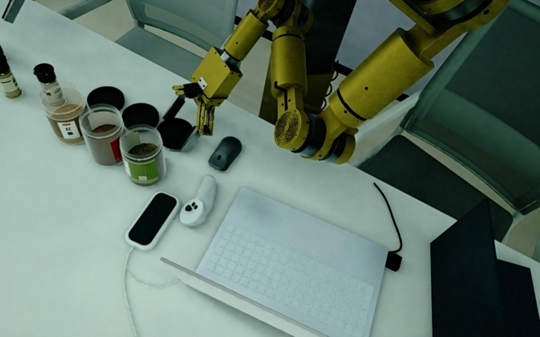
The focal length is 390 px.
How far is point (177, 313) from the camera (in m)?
0.708
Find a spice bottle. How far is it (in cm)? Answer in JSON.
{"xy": [8, 79], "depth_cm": 87.4}
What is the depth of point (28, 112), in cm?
90.7
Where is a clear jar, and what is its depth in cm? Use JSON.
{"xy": [63, 109], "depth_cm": 78.5}
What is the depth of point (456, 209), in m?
1.162
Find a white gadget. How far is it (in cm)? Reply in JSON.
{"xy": [199, 212], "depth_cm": 76.9}
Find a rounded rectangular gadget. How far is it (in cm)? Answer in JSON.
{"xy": [147, 239], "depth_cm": 76.0}
